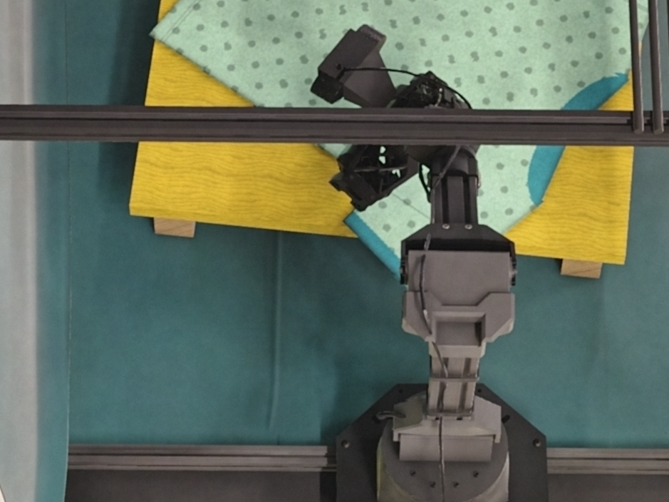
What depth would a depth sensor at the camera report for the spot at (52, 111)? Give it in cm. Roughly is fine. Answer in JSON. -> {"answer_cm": 235}
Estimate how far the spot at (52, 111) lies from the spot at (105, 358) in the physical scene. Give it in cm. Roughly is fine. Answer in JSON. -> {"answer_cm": 103}
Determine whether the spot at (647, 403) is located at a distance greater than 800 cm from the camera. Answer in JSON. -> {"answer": false}
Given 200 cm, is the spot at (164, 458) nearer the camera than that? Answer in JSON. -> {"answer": false}
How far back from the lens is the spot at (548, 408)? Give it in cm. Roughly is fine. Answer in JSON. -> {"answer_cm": 334}
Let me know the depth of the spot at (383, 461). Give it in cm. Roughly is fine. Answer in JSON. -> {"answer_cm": 319}
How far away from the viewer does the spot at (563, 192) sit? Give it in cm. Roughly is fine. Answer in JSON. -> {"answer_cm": 335}
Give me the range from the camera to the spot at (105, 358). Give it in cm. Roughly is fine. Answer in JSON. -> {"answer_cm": 336}
